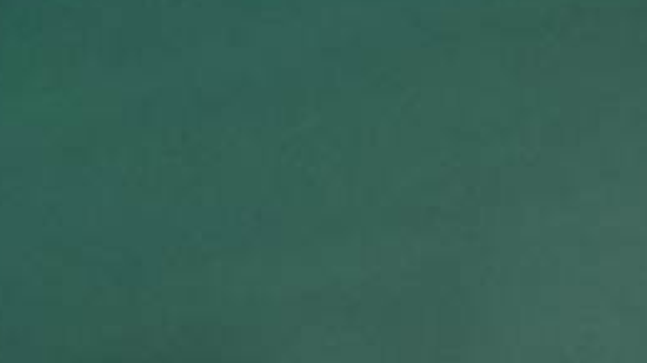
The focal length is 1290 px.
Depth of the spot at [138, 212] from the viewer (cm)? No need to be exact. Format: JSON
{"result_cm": 19}
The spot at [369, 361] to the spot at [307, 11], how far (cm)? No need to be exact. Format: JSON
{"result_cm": 5}
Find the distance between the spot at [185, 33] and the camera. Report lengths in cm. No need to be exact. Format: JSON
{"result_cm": 20}
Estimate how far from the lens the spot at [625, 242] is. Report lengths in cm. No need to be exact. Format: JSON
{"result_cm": 20}
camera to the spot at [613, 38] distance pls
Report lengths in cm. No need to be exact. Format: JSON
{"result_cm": 20}
